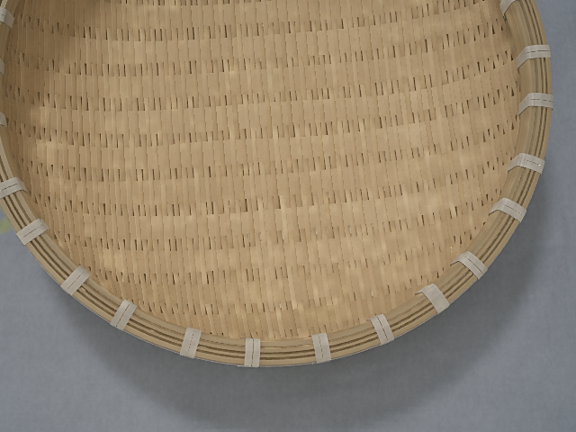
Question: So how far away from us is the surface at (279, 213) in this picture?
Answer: 451mm.

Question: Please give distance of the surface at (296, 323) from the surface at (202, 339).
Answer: 66mm.

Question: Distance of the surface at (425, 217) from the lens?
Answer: 444mm.

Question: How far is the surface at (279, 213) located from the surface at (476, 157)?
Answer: 111mm.

